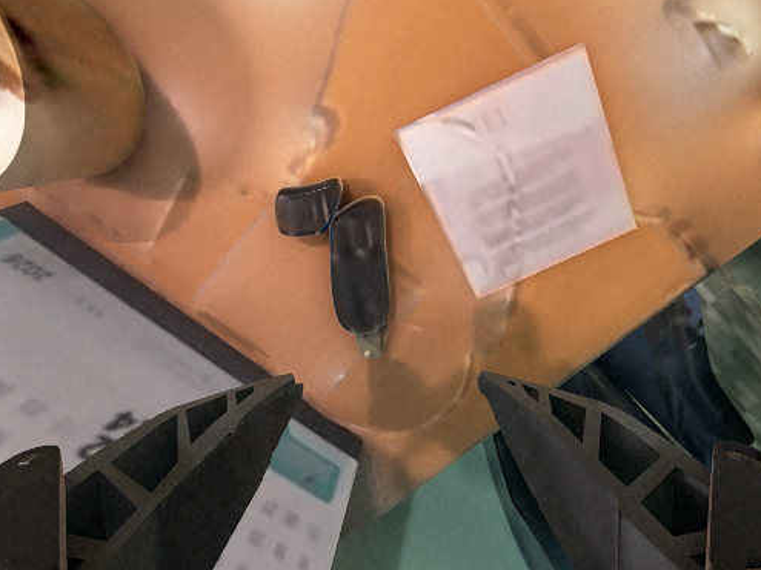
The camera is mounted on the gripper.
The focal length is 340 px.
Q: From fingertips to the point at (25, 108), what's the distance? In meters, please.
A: 0.156 m, roughly.
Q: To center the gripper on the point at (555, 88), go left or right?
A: Right for the point at (555, 88).
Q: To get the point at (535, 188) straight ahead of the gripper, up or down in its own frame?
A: It's up in the gripper's frame.
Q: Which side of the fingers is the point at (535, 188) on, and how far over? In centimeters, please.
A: 7.8 cm right or so.
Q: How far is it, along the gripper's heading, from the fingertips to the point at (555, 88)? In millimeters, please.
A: Close to 63 mm.
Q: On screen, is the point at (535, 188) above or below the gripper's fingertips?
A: In the frame, the point at (535, 188) is above the gripper's fingertips.
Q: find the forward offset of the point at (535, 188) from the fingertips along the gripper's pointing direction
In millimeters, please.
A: I'd say 74 mm.
